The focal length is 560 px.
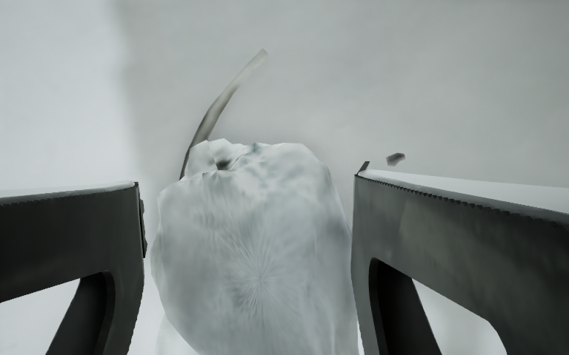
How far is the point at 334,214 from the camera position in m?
0.09

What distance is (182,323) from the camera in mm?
90

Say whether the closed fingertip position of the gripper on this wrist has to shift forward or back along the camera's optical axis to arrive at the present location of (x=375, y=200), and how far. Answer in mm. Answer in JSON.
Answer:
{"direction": "back", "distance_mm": 23}

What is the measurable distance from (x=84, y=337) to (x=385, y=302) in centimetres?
4.0

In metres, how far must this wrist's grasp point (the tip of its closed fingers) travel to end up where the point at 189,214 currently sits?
0.01

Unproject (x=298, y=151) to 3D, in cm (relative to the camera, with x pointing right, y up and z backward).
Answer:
(0.2, 0.4, -9.2)

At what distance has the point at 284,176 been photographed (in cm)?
9.1

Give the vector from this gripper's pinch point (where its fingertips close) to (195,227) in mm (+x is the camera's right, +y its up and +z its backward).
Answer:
(-9, -3, 0)

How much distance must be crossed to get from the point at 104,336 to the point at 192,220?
1.02 inches

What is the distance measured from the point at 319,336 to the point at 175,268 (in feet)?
0.08

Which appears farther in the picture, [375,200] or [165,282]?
[165,282]

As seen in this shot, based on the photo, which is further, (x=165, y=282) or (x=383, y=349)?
(x=165, y=282)

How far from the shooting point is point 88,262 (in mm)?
63

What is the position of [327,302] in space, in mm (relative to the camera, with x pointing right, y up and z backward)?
(7, -20, -90)

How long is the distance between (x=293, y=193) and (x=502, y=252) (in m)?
0.06

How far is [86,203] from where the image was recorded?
0.204 ft

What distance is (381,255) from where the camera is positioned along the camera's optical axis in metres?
0.07

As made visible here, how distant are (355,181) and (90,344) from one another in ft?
0.14

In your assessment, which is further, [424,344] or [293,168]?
[293,168]

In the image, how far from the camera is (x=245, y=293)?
0.09 m

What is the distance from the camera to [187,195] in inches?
3.61

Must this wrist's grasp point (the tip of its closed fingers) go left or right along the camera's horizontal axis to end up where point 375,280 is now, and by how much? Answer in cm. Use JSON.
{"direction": "right", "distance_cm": 1.8}

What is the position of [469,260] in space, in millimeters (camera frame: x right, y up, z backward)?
(13, -6, -39)

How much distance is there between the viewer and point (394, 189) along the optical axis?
0.06 meters
